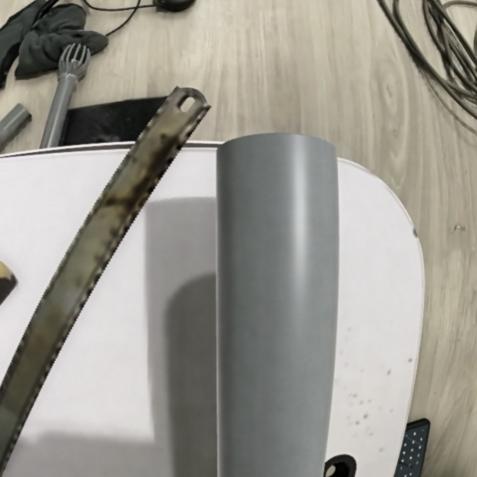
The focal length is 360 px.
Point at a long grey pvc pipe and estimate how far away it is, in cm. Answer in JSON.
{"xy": [273, 268], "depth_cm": 8.0}
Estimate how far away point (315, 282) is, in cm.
8.1
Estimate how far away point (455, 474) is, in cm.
49.2
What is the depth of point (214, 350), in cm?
15.4
